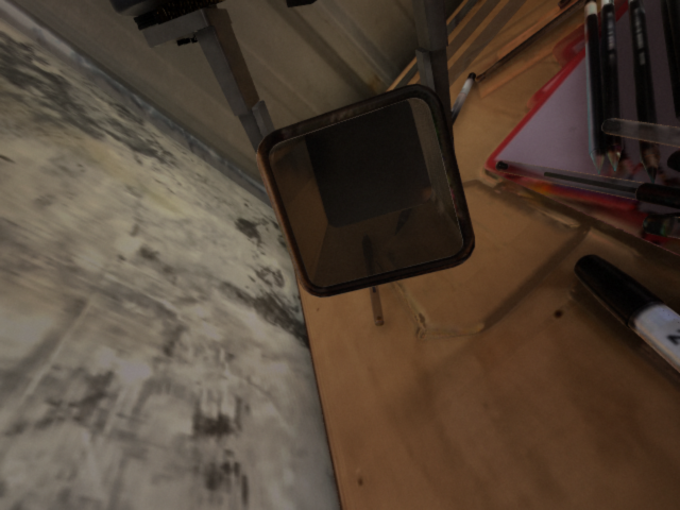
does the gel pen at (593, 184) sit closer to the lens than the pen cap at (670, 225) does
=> no
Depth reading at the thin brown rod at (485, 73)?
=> roughly 33.7 centimetres
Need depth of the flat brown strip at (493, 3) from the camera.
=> roughly 40.0 centimetres
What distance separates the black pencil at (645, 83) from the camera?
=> roughly 19.8 centimetres
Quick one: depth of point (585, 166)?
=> roughly 20.9 centimetres
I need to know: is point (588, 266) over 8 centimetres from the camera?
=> yes
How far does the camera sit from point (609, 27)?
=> roughly 24.0 centimetres
